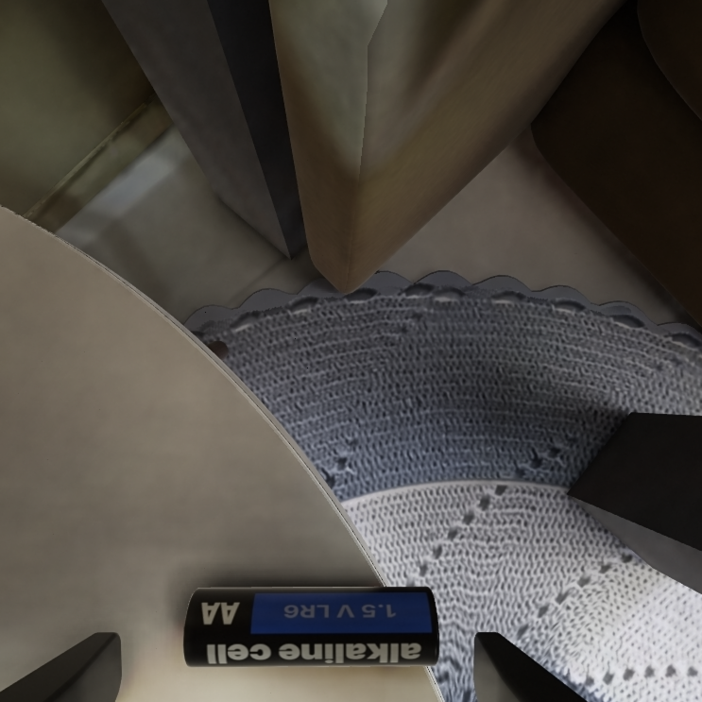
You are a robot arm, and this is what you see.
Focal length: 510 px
the surface at [388, 528] distance from the surface at [576, 56]: 591mm
distance the surface at [361, 348] to the black battery @ [267, 642]: 602mm
camera-to-black battery @ [267, 642] distance: 99mm
the surface at [388, 528] camera distance: 675mm
camera-to-surface at [576, 56] distance: 541mm
camera range to the surface at [302, 391]: 688mm
